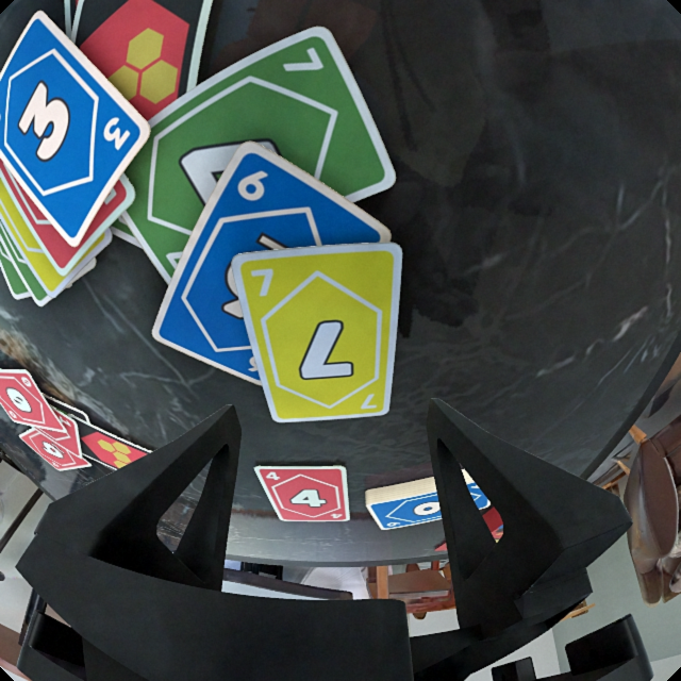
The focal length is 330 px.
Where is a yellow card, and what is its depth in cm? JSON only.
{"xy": [313, 299], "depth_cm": 11.1}
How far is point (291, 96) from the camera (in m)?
0.073
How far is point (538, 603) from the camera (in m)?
0.041
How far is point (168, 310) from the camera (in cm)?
11.1
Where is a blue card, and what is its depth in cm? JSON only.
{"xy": [255, 203], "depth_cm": 8.9}
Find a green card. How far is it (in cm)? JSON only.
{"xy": [37, 294], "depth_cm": 10.6}
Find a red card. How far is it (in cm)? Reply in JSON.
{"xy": [296, 485], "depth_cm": 19.4}
